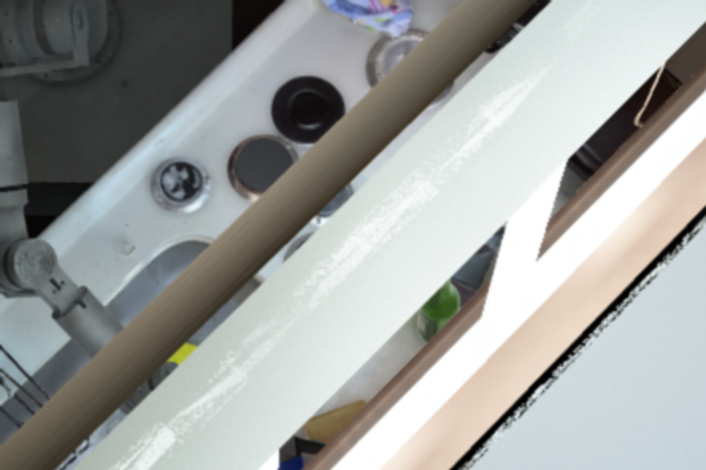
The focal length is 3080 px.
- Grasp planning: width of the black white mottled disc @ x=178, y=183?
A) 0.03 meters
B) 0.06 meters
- B)
